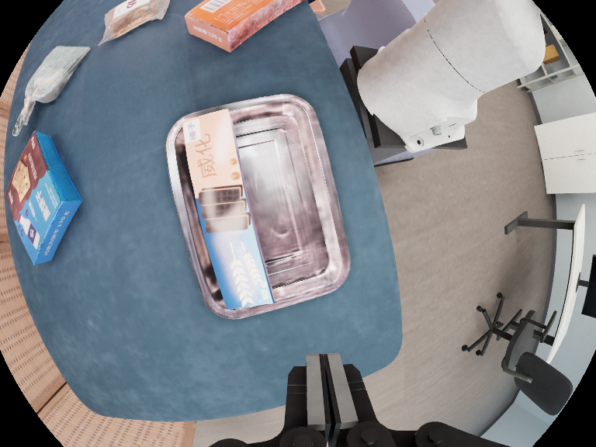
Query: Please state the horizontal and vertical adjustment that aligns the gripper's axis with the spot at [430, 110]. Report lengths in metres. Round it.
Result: right 0.14 m, up 0.18 m
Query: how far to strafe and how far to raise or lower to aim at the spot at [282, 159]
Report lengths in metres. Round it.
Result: left 0.03 m, up 0.12 m
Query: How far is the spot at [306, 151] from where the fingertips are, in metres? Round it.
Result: 0.24 m
